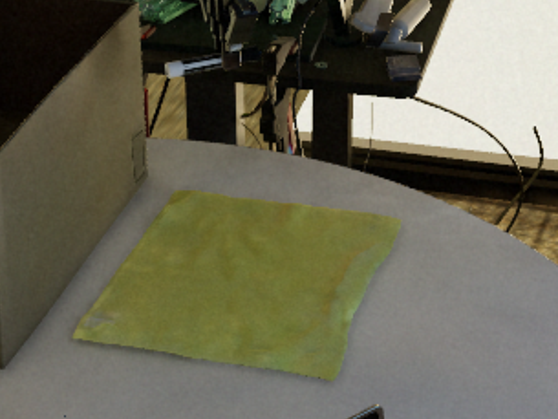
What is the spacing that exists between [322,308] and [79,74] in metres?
0.401

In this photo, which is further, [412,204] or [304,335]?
[412,204]

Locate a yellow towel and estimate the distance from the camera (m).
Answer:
(284, 295), 1.819 m

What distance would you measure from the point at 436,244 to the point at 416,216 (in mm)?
70

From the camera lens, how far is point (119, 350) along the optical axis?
1736mm

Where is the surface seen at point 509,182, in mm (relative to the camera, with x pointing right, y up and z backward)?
(504, 61, -3388)

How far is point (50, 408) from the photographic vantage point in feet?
5.387

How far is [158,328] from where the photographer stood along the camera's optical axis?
1.759 metres

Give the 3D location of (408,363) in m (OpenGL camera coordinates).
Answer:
(0.144, -0.172, -1.717)

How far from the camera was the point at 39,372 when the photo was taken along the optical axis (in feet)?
5.574

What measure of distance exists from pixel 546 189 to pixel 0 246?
6.376ft

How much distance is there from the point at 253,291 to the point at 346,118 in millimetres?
1431

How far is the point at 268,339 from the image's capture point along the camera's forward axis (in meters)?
1.741

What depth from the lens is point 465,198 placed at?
3421 millimetres

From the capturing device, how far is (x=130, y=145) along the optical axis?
2002 millimetres

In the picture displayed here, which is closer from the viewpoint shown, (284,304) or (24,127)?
(24,127)

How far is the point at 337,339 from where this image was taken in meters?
1.748

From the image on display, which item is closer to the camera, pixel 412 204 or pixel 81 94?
pixel 81 94
